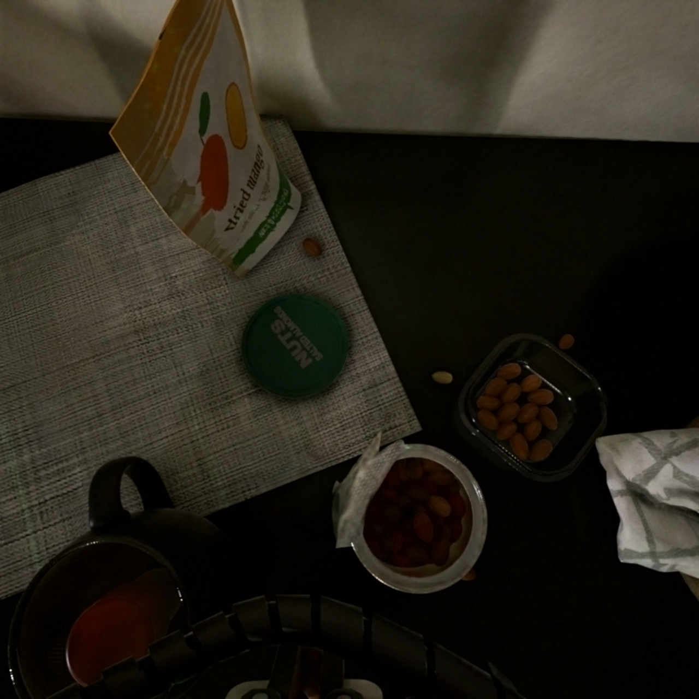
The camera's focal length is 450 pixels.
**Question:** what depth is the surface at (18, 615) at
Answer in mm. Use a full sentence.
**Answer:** The distance between the lens and the surface at (18, 615) is 223 millimetres.

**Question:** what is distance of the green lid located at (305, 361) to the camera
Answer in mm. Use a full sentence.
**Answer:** The green lid located at (305, 361) is at a depth of 357 millimetres.

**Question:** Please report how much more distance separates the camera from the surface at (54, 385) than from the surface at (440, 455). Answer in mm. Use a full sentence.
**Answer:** The offset in depth of the surface at (54, 385) relative to the surface at (440, 455) is 74 millimetres.

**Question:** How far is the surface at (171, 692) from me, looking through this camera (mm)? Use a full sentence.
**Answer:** From where the picture was taken, the surface at (171, 692) is about 218 millimetres away.

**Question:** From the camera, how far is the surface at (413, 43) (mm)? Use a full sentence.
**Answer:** From where the picture was taken, the surface at (413, 43) is about 339 millimetres away.

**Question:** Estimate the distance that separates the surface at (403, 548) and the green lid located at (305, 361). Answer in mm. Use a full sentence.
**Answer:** In the real scene, the surface at (403, 548) and the green lid located at (305, 361) are separated by 155 millimetres, point to point.

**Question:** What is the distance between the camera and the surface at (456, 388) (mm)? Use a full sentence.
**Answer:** The surface at (456, 388) lies at roughly 359 millimetres from the camera.

